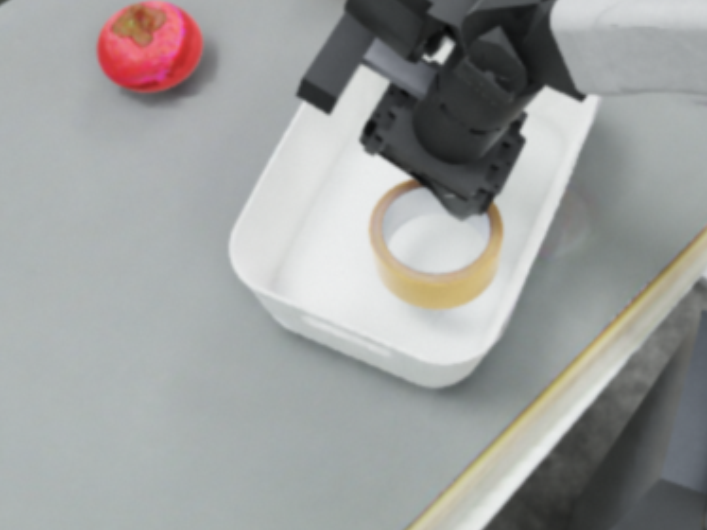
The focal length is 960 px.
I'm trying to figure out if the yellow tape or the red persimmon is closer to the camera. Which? the yellow tape
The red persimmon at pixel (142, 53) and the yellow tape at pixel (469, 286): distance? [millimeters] 347 mm
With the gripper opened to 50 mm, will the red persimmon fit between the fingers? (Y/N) N
